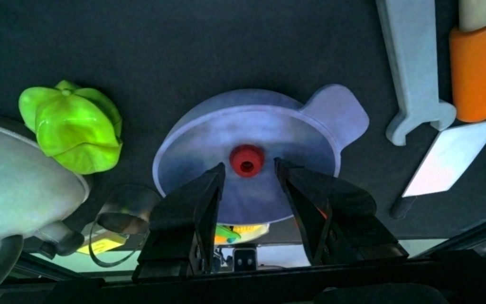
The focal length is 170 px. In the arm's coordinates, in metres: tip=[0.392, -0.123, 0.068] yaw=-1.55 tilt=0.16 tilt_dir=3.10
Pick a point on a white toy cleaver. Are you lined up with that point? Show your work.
White toy cleaver: pixel (446, 171)
Spot straight below the gripper: (248, 159)
Gap right in the picture ≈ 0.219 m
Gap up in the picture ≈ -0.042 m
Picture right, in the arm's axes = (cos(yaw), sin(yaw)) = (cos(-1.55), sin(-1.55)) = (0.021, -1.000)
Picture up, in the arm's axes = (-sin(yaw), cos(yaw)) = (1.000, 0.021)
Move = gap right * picture right + gap up * picture up = 0.219 * (0.021, -1.000) + (-0.042) * (1.000, 0.021) = (-0.037, -0.220) m
Goal = tip + move = (0.392, -0.123) + (-0.037, -0.220) = (0.355, -0.343) m
Distance to move = sqrt((-0.037)^2 + (-0.220)^2) = 0.223 m
Lined up (within 0.02 m)? 0.223 >= 0.02, so no
